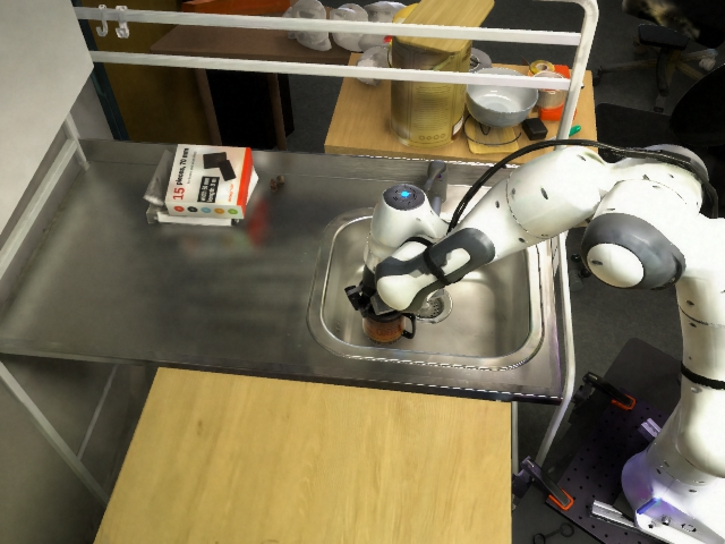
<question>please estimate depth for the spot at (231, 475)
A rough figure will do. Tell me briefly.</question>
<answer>The depth is 1.2 m.</answer>
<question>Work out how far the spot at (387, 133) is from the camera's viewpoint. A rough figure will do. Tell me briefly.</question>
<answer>It's about 1.7 m away.</answer>
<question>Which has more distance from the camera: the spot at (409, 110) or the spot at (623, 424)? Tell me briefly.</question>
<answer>The spot at (409, 110) is more distant.</answer>
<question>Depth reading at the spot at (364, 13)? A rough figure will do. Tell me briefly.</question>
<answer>The camera is 2.0 m from the spot at (364, 13).</answer>
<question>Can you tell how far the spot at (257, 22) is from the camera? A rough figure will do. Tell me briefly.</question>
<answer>Close to 1.3 m.</answer>
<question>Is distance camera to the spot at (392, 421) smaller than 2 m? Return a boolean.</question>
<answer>True</answer>
